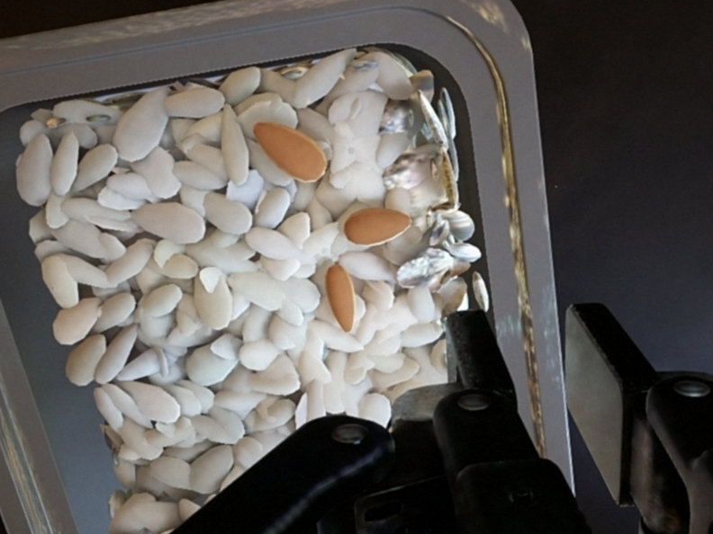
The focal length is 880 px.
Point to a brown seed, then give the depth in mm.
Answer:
(339, 296), 207 mm

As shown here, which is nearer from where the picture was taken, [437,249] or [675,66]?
[437,249]

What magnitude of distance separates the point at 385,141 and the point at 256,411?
0.08m

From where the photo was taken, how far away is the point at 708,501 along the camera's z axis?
0.323 ft

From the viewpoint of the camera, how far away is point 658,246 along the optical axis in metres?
0.26

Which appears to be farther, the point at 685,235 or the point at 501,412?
the point at 685,235

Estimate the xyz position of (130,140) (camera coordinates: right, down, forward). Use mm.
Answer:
(-52, -29, 205)

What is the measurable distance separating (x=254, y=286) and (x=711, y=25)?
0.473 ft

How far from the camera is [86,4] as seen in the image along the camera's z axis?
0.777 feet

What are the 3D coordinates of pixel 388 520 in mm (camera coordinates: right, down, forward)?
(4, 34, 116)

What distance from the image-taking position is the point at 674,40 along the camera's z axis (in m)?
0.24

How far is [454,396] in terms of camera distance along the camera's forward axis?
0.12 metres

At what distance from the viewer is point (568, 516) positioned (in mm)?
89

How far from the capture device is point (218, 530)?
3.90 inches

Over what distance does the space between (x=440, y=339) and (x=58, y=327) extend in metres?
0.10

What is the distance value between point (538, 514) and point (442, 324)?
0.436 ft

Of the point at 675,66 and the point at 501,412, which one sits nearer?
the point at 501,412

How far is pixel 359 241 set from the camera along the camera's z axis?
203 millimetres
